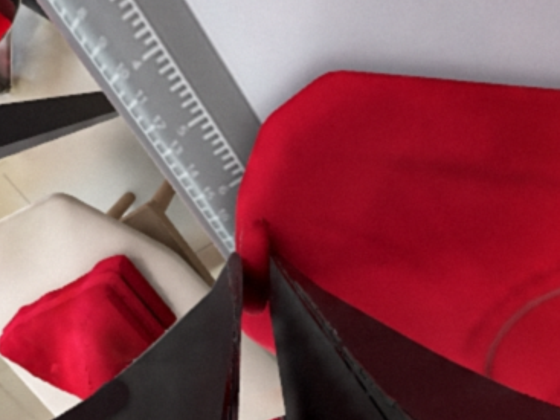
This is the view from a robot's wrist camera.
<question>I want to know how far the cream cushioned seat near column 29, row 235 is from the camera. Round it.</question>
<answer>roughly 38 centimeters</answer>
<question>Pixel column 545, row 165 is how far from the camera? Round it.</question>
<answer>roughly 11 centimeters</answer>
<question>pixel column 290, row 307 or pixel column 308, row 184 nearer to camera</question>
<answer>pixel column 290, row 307</answer>
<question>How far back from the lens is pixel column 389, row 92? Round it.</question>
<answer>roughly 9 centimeters</answer>
